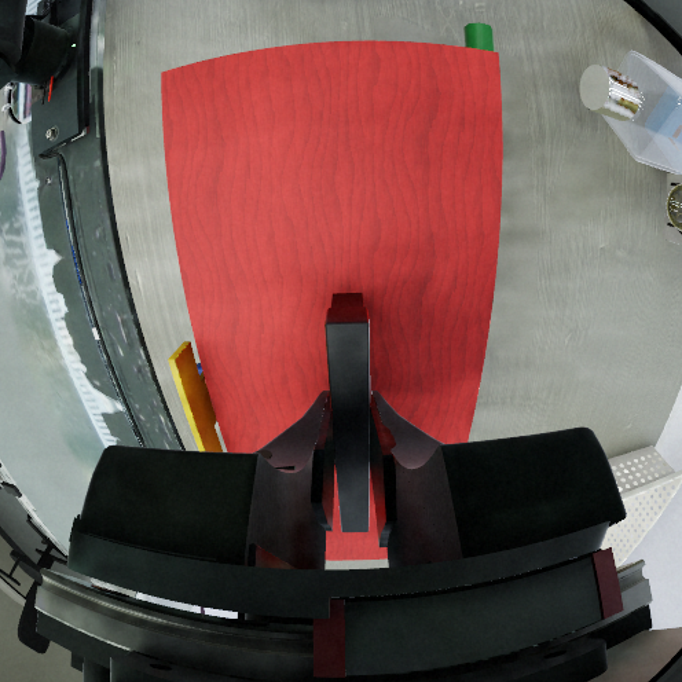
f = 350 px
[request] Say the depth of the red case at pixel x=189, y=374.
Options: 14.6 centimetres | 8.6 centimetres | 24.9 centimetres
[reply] 14.6 centimetres
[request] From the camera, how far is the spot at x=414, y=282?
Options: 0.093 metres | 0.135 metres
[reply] 0.135 metres
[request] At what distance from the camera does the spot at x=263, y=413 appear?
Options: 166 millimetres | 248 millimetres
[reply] 166 millimetres
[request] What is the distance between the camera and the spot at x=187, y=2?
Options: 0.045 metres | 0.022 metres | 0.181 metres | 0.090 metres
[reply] 0.181 metres
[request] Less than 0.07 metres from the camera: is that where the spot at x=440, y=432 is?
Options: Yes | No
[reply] No
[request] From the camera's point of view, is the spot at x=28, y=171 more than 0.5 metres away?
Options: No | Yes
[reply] No
